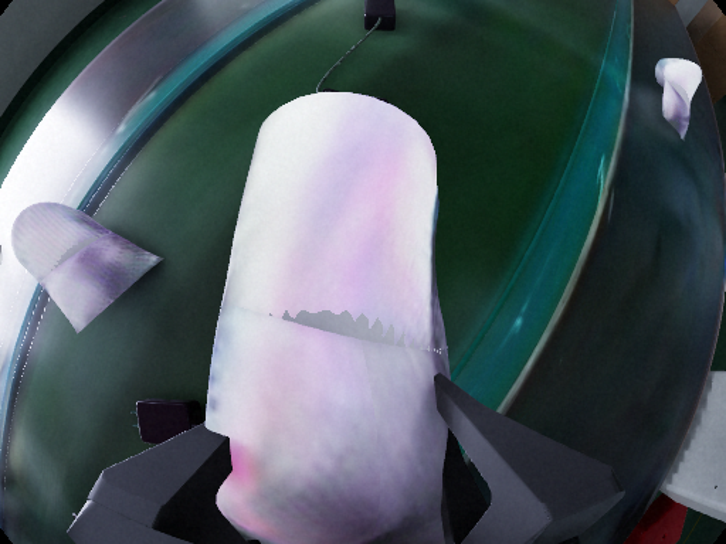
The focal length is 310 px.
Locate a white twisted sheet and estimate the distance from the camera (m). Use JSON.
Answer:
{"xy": [65, 241], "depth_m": 0.192}

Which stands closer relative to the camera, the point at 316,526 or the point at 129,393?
the point at 316,526

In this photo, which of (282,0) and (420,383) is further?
(282,0)

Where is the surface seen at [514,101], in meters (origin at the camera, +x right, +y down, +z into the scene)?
(0.168, -0.190, 0.275)

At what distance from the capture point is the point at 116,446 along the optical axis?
0.670ft

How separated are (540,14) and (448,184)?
1.417 feet

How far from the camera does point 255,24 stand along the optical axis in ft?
0.989

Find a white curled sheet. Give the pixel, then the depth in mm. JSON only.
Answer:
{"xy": [672, 119], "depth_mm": 254}

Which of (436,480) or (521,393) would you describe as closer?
(436,480)

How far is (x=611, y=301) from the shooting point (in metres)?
0.223

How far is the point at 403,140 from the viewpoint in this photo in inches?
2.45

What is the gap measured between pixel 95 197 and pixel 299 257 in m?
0.374

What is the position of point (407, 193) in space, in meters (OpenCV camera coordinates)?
(0.011, -0.019, 0.073)

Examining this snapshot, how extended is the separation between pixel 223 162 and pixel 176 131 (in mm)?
91

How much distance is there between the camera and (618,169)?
0.252 m

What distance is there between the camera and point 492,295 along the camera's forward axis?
233 mm

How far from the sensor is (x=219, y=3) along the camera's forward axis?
32.4 cm

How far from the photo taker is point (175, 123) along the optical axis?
0.903 ft

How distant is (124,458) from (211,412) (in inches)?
11.61
